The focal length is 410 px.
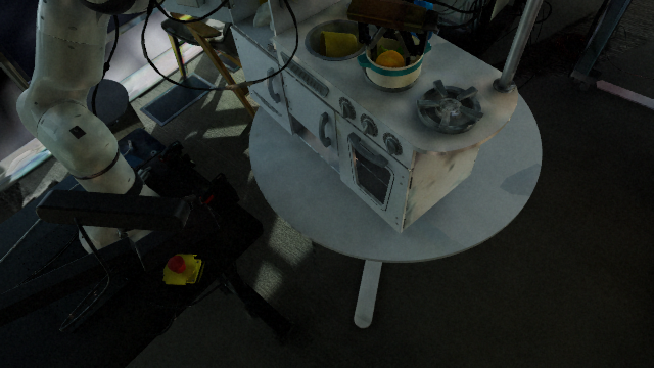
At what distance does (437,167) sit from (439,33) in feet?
6.115

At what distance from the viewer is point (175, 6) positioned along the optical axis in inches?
51.38

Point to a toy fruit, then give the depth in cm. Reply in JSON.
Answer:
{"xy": [393, 60], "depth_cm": 85.4}

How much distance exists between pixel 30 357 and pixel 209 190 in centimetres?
56.6

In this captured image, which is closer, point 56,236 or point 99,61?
point 99,61

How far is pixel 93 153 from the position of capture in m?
0.783

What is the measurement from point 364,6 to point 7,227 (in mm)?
1158

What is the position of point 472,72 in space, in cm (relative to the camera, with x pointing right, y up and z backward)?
(33.2, 25.5, -94.6)

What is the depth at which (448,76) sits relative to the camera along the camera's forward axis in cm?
94.4

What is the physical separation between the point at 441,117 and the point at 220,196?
664 mm

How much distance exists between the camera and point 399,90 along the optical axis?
92.1 centimetres

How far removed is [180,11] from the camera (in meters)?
1.315

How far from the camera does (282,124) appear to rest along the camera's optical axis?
1401 millimetres

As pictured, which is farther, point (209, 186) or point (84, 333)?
point (209, 186)

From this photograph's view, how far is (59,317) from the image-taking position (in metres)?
1.006

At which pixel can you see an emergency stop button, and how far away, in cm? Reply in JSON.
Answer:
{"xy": [178, 273], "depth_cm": 100.7}

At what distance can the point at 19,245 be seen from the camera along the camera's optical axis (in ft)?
3.742

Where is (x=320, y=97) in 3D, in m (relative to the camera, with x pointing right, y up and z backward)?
(-0.017, 0.222, -1.066)

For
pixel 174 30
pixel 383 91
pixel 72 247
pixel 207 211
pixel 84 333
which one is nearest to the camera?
pixel 207 211
